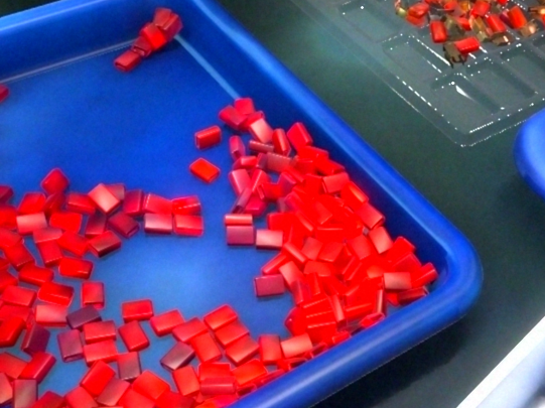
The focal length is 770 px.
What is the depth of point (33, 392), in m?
0.256
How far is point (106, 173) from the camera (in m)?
0.327
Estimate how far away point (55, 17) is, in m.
0.360
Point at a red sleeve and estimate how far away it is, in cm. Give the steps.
Position in the image: (214, 133)
Opposite edges: (195, 142), (220, 133)
Span in pixels = √((220 − 195)² + (142 − 133)²) = 27 px
True span ≈ 1.2 cm
Depth = focal length × true span / span in pixels = 770 × 1.2 / 27 = 34.2 cm
